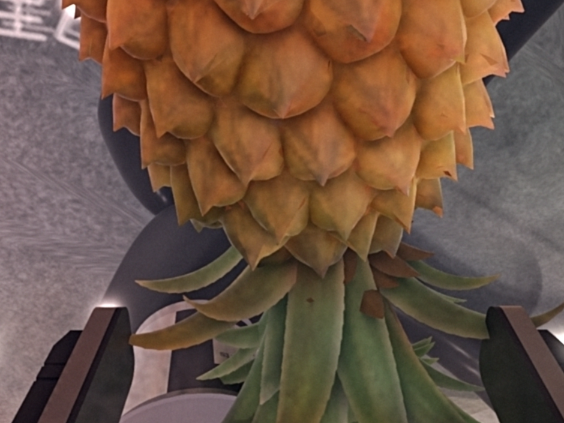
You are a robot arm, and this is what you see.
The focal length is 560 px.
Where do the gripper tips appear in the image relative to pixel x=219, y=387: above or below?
In the image, the gripper tips are above pixel x=219, y=387.
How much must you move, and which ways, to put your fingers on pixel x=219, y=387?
To bring the fingertips to pixel x=219, y=387, the gripper must move 0.026 metres to the left, 0.040 metres down and 0.018 metres forward.
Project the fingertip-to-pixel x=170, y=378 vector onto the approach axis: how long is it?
The approach depth from the fingertips to pixel x=170, y=378 is about 0.021 metres.
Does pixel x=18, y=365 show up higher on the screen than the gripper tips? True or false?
False.
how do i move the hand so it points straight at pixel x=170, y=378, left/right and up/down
The planar move that aligns the end effector with pixel x=170, y=378 is 0.041 metres to the left and 0.040 metres down.
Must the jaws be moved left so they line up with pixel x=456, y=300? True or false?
False
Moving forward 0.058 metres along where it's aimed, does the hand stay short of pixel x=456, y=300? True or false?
False
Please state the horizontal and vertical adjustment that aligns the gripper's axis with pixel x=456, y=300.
The sideways and vertical offset from the gripper's axis to pixel x=456, y=300 is 0.051 metres to the right and 0.021 metres down.
